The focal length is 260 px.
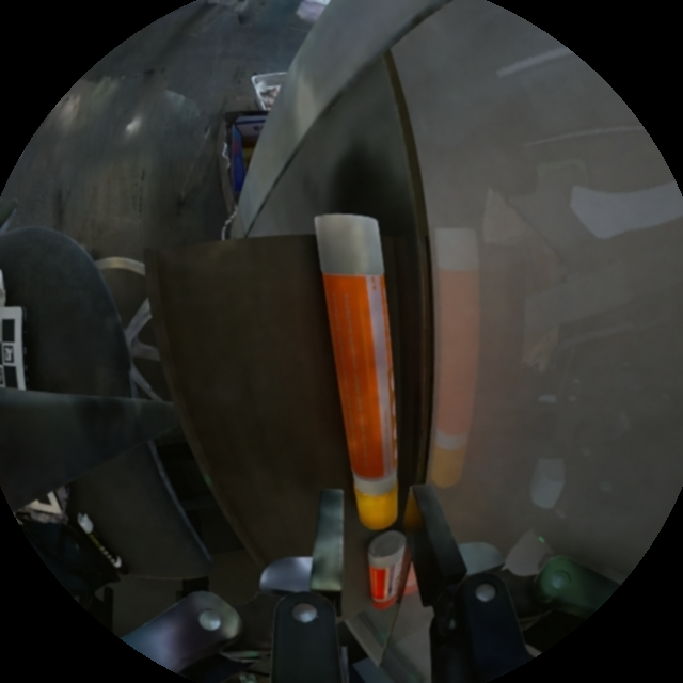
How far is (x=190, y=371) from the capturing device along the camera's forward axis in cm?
6.1

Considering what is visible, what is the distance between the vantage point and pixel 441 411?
0.274 feet

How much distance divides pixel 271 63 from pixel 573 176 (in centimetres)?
147.8

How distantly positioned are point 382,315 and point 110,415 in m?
0.106

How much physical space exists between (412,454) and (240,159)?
0.807 m

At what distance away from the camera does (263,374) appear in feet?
0.236

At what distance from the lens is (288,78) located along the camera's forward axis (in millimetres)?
137

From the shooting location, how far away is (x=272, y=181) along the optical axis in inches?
8.82

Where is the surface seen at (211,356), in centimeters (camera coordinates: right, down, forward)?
(-3.5, 0.4, 6.4)

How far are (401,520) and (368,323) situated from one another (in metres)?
0.123

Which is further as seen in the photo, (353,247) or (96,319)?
(96,319)

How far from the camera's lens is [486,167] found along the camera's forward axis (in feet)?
0.155

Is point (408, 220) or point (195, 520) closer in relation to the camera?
point (408, 220)

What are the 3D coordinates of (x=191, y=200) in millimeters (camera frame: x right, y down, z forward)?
(-542, -512, 715)

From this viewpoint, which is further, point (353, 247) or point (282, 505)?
point (282, 505)

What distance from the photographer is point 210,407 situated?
2.58 inches

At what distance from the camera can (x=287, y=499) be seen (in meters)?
0.084
